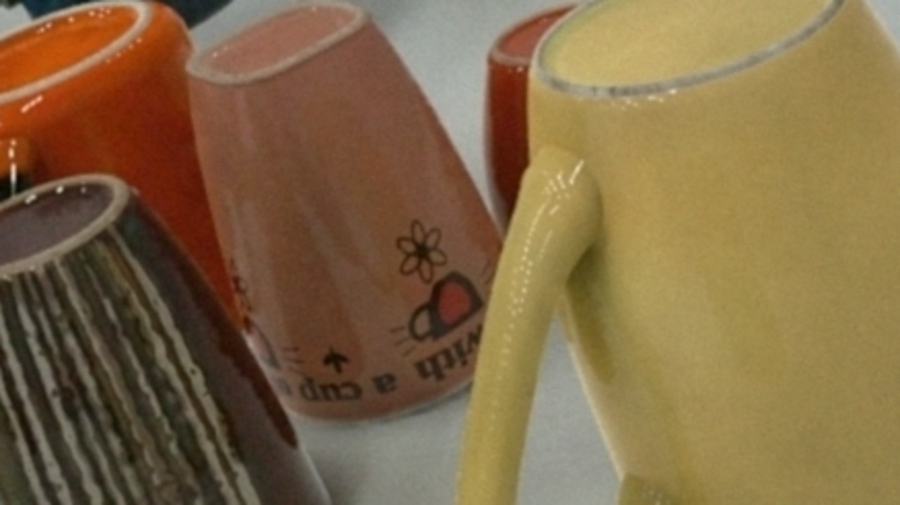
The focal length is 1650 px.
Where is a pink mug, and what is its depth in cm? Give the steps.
Location: (351, 273)
Opposite edges: (259, 18), (424, 405)
Apparent size = √((424 − 259)² + (405 − 18)²) = 421 px
Real size ≈ 10.3 cm
Distance = focal length × real size / apparent size = 1650 × 10.3 / 421 = 40.4 cm
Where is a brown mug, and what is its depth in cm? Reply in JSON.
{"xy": [60, 341], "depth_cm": 32.0}
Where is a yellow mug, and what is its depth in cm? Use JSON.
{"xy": [882, 433], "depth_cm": 26.9}
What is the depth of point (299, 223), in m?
0.382
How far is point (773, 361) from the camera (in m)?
0.266
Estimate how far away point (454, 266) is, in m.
0.394
